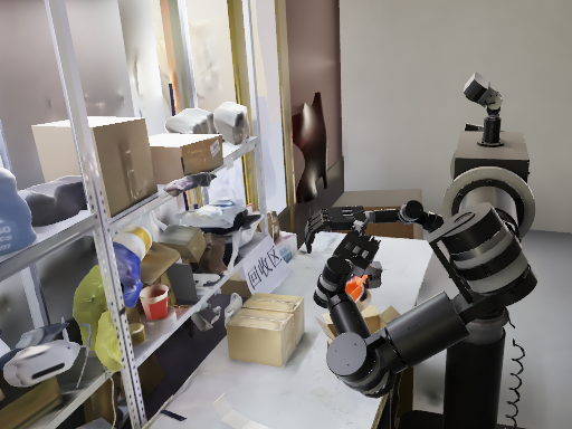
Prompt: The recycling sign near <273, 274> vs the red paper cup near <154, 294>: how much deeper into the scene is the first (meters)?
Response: 0.62 m

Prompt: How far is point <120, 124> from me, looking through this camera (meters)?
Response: 1.49 m

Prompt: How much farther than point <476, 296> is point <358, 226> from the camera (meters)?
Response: 0.87 m

